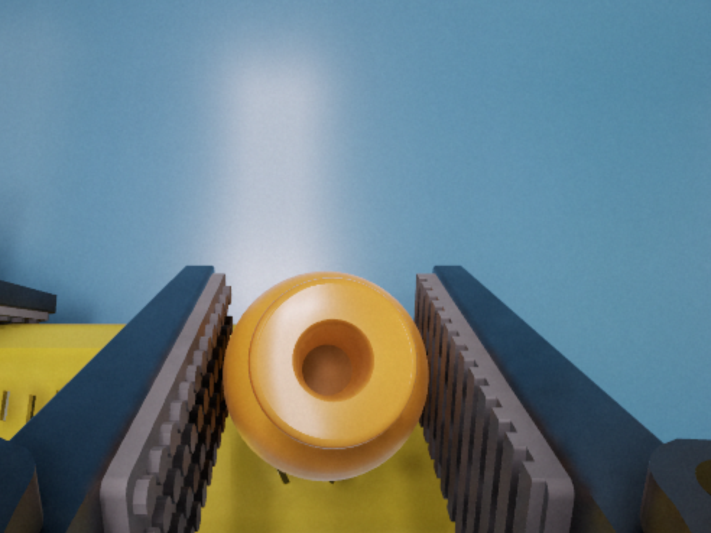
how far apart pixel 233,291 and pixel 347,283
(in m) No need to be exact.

0.12 metres

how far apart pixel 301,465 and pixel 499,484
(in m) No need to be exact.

0.03 metres

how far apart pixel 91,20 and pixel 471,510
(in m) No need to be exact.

0.20 metres

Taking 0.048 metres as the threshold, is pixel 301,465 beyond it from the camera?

Yes

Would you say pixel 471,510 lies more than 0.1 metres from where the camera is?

No

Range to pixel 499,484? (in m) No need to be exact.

0.05 metres

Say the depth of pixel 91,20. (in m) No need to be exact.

0.19 metres

